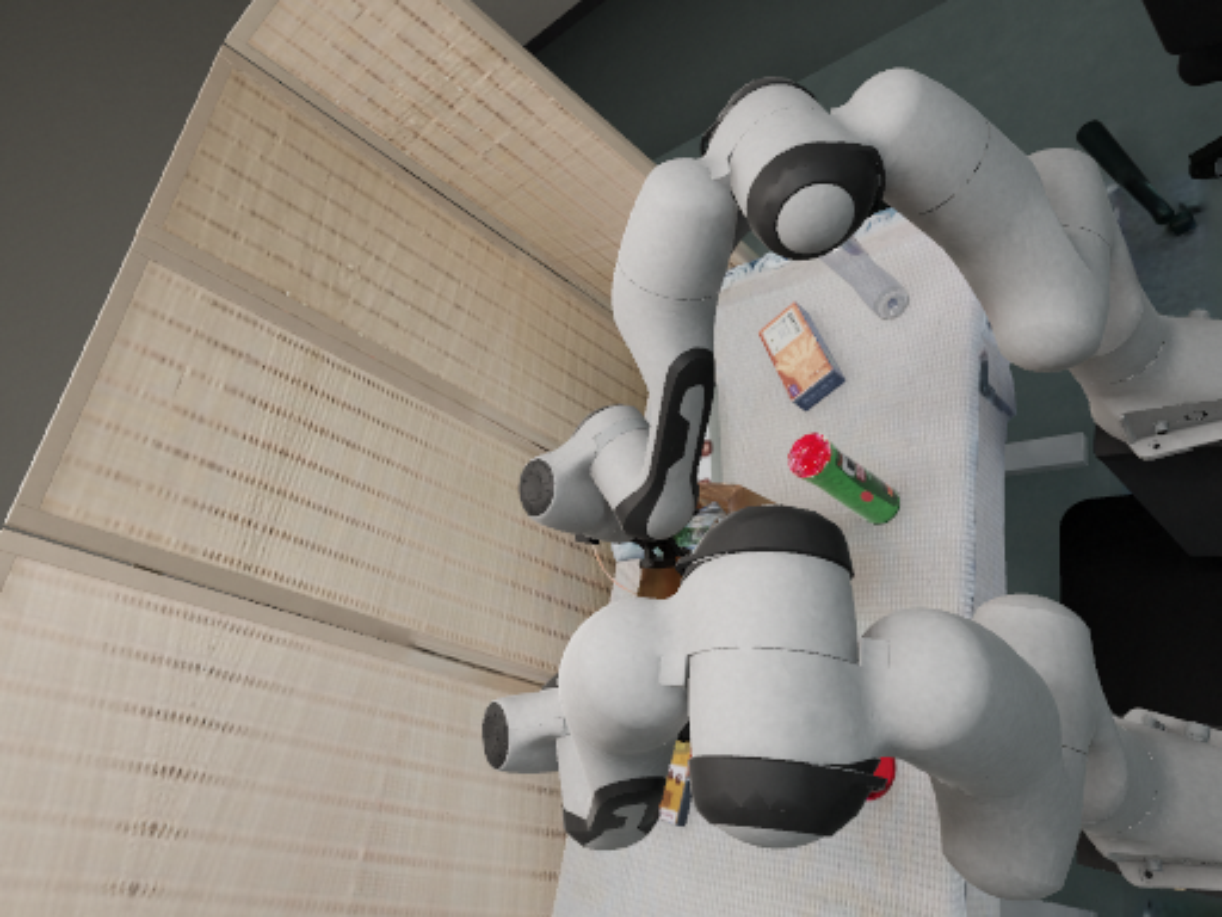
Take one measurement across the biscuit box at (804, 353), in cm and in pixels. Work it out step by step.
Real size ≈ 10.1 cm
Edge pixels: (775, 370), (825, 342)
Size in pixels = sqrt((825 - 775)^2 + (370 - 342)^2) = 57 px
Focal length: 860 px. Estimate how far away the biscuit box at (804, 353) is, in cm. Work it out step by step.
Distance = focal length * real size / size in pixels = 860 * 10.1 / 57 = 152.4 cm
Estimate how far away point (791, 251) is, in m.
0.756
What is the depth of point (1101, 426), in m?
1.132
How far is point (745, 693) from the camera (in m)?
0.516
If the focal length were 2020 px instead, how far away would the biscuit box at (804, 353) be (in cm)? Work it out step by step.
Distance = focal length * real size / size in pixels = 2020 * 10.1 / 57 = 357.9 cm
